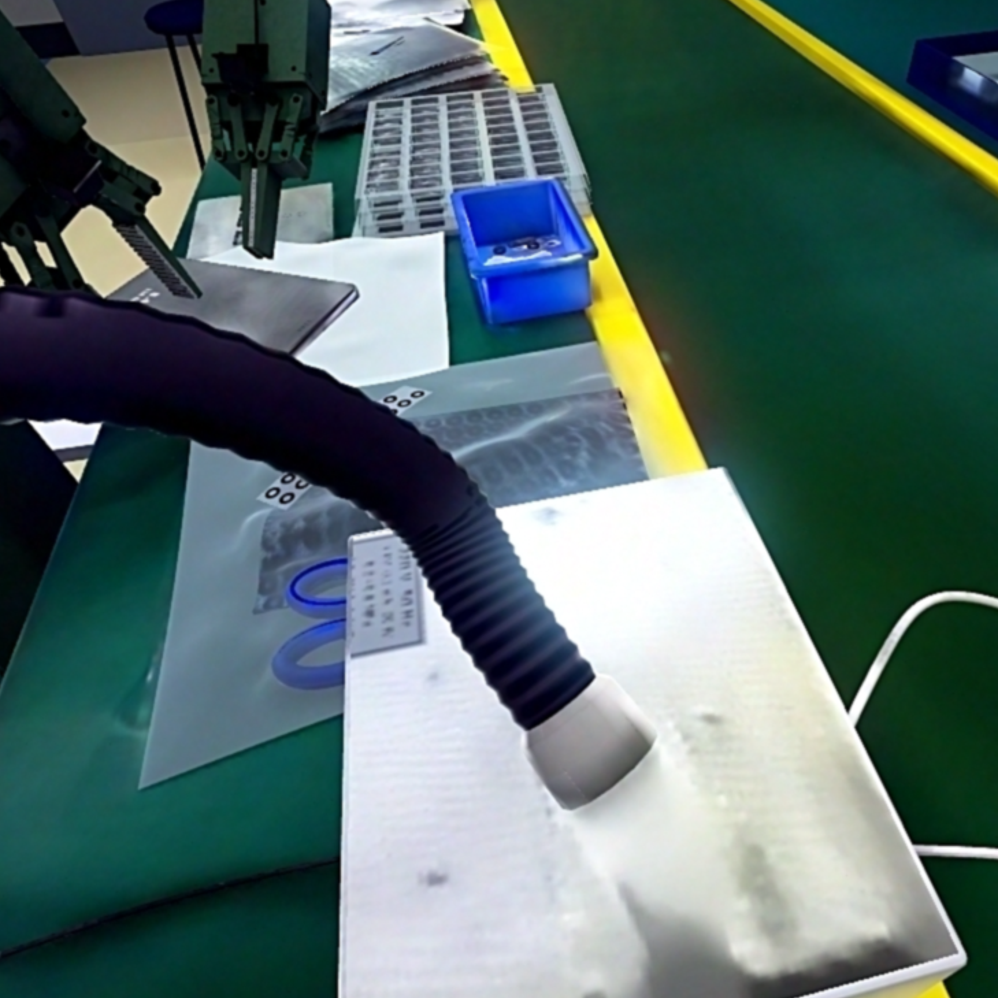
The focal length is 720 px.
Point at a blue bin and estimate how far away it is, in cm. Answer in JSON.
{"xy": [561, 225], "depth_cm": 63.9}
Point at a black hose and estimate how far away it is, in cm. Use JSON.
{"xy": [204, 394], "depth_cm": 16.9}
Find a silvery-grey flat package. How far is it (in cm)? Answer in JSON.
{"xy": [419, 49], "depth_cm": 92.0}
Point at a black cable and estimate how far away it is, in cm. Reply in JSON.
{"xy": [62, 934], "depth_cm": 29.0}
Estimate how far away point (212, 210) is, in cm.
74.0
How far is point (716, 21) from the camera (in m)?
1.15
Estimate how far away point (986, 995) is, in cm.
27.2
